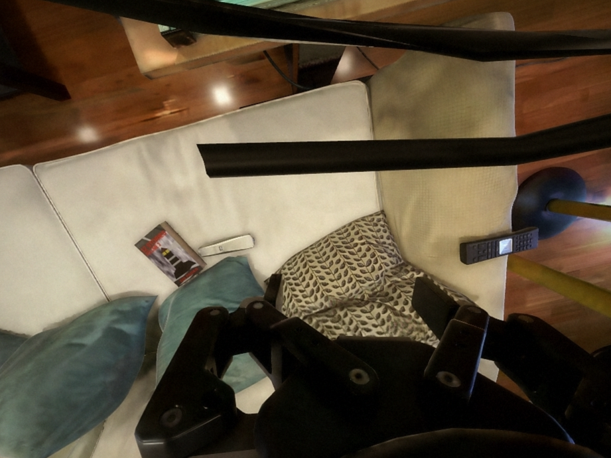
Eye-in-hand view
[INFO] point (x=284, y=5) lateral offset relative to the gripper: Left by 6 cm
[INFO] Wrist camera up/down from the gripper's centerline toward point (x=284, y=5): Up
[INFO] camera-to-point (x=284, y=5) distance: 33 cm
